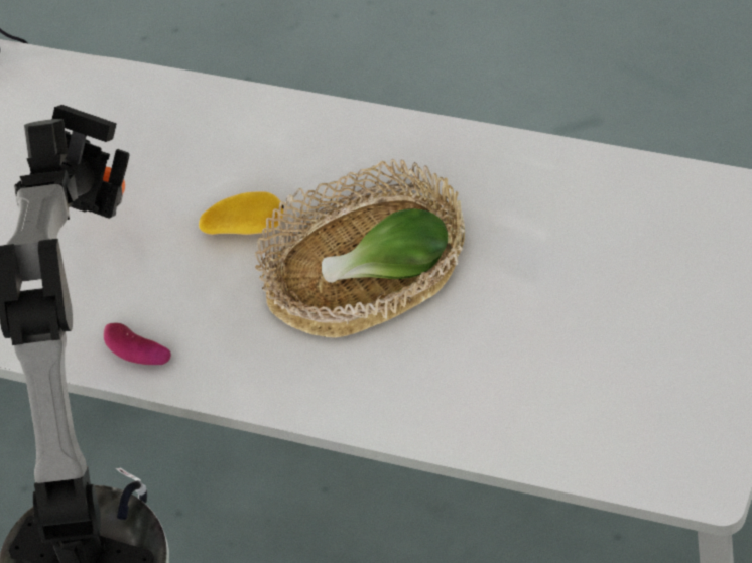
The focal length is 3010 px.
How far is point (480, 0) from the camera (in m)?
5.71
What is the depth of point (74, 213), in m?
4.56
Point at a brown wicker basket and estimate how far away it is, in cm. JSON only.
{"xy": [344, 309], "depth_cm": 428.0}
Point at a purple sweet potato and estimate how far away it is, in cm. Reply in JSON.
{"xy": [121, 343], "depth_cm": 433.9}
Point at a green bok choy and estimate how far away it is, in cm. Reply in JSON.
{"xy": [411, 246], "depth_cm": 431.7}
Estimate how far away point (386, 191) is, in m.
4.48
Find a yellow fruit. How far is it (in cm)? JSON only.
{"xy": [234, 217], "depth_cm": 444.2}
